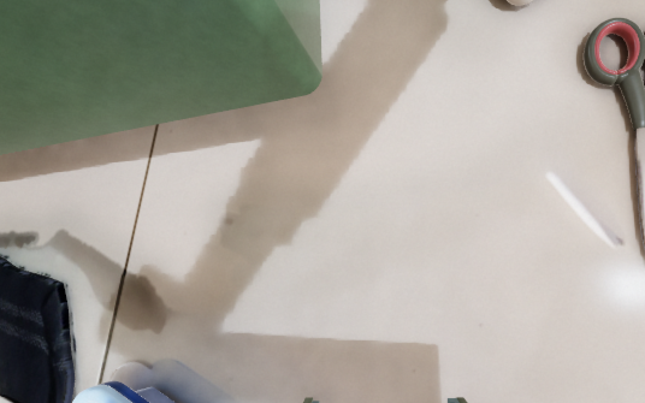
Estimate depth: the surface at 128,393. Answer in centimeters. Answer in JSON.
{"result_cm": 21.7}
distance camera the blue plastic tray located at 148,397
Answer in centimeters. Answer in JSON.
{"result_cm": 23.6}
In terms of depth, which comes first from the camera: the surface at 217,92 or the surface at 187,379? Answer in JSON.
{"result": "surface at 217,92"}
